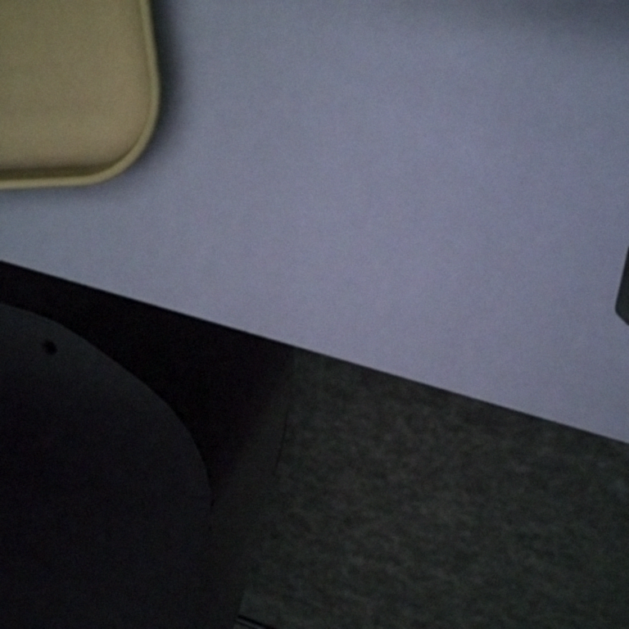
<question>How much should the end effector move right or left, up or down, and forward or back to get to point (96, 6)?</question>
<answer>Left: 6.2 cm, up: 2.3 cm and forward: 17.3 cm.</answer>
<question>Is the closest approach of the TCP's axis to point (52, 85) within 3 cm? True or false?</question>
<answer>False.</answer>
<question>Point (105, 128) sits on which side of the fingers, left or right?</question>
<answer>Left.</answer>
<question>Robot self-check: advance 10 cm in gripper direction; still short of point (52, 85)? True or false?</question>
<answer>True.</answer>
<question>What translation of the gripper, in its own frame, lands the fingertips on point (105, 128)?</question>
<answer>Left: 6.4 cm, down: 1.7 cm and forward: 16.8 cm.</answer>
